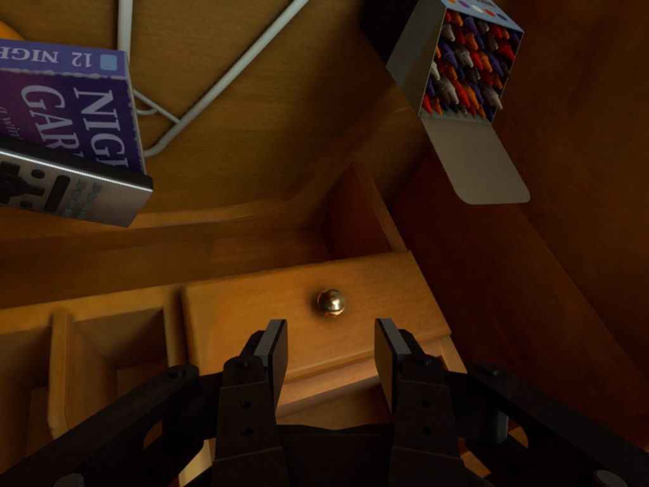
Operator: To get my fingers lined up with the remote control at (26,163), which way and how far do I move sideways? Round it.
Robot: left: 17 cm
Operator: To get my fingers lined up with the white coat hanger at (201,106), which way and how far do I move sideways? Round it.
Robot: left: 11 cm
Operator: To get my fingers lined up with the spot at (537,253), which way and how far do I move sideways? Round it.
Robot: right: 20 cm
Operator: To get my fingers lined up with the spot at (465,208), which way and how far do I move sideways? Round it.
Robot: right: 16 cm
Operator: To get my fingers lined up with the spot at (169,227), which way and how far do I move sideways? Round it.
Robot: left: 18 cm
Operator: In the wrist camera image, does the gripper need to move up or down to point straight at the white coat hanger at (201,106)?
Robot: up
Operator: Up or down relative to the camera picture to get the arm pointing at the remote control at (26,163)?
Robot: up
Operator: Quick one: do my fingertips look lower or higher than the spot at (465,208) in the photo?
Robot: lower
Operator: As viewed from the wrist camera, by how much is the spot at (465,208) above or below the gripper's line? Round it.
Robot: up: 5 cm
